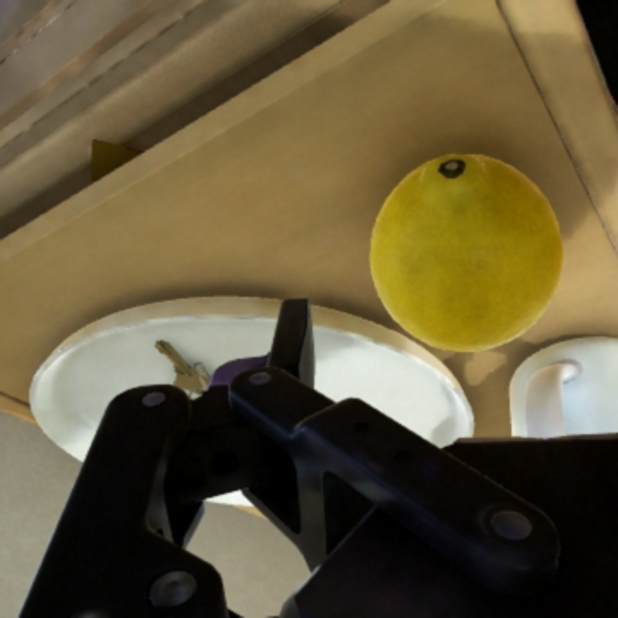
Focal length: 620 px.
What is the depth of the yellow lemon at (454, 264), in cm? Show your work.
True size ≈ 6.5 cm
Edge pixels: (397, 322), (535, 184)
Size in the image = sqrt((535 - 397)^2 + (322 - 184)^2) = 195 px
Depth = focal length * true size / size in the image = 620 * 6.5 / 195 = 20.7 cm
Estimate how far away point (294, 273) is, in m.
0.291
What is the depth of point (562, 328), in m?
0.327
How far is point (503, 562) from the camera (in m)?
0.073
